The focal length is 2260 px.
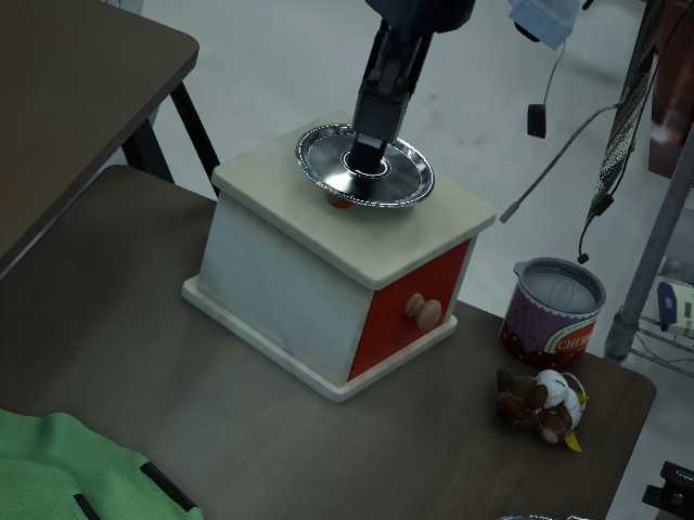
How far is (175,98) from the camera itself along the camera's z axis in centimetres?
168.8

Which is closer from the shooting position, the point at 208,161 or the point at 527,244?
the point at 208,161

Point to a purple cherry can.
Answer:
(534, 332)

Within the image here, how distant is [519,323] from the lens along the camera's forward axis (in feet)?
5.353

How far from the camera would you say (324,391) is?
1.552 meters

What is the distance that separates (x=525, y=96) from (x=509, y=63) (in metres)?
0.095

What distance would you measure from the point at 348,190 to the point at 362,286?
68 mm

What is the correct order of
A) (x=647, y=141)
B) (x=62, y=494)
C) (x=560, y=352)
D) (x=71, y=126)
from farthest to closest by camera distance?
(x=647, y=141)
(x=560, y=352)
(x=71, y=126)
(x=62, y=494)

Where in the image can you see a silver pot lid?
(399,178)

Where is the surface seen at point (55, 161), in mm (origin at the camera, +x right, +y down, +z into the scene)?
(-191, -64, 1479)

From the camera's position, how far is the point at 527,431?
1.578m

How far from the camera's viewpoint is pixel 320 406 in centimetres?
154.5

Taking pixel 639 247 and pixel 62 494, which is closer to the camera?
pixel 62 494

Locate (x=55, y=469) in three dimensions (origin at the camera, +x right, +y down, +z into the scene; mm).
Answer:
(-182, 131, 1413)

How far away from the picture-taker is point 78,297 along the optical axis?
1.580 metres

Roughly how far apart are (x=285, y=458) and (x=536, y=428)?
0.616 ft

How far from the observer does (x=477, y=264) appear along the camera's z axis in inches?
119.50

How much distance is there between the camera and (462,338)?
5.412ft

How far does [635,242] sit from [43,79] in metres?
1.743
